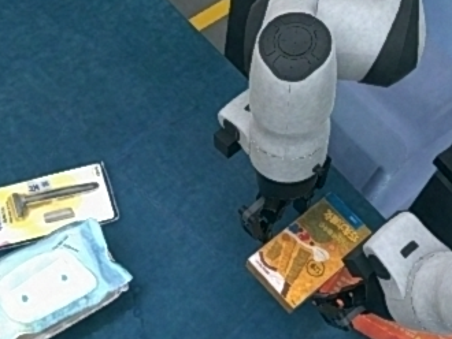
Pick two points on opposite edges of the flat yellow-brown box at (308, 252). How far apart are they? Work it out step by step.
Physical size ~ 15.4 cm
Opposite edges: (267, 288), (353, 214)
Size in the image = sqrt((353 - 267)**2 + (288 - 214)**2) = 113 px
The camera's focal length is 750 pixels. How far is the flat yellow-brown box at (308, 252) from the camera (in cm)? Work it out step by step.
Depth = focal length * physical size / size in the image = 750 * 15.4 / 113 = 102.2 cm
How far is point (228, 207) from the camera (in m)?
1.11
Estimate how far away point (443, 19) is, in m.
1.20
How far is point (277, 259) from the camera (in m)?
0.96
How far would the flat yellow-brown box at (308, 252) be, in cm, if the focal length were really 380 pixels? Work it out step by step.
Depth = focal length * physical size / size in the image = 380 * 15.4 / 113 = 51.8 cm
